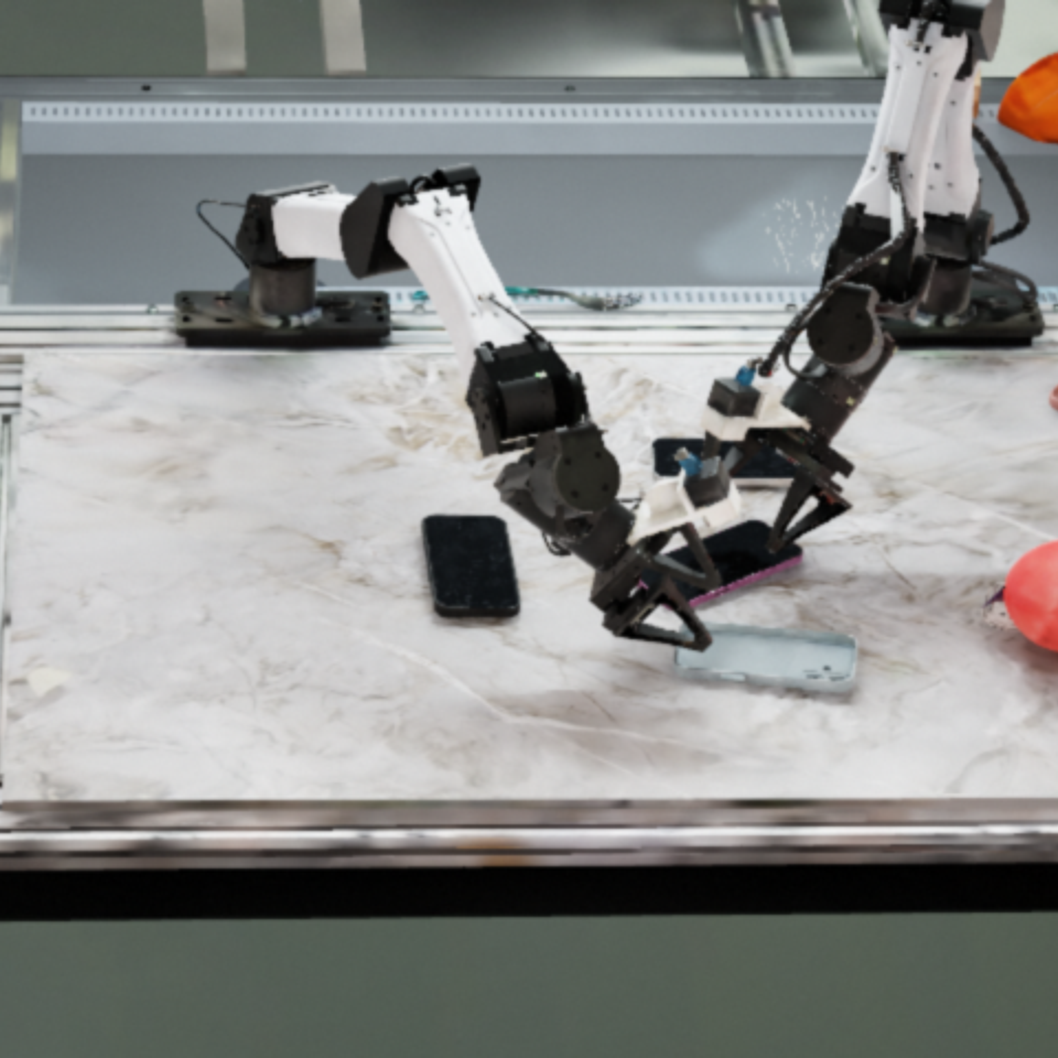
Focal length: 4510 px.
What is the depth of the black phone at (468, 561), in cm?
405.9
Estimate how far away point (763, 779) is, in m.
3.612
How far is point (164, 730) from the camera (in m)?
3.648
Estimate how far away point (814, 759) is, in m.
3.637
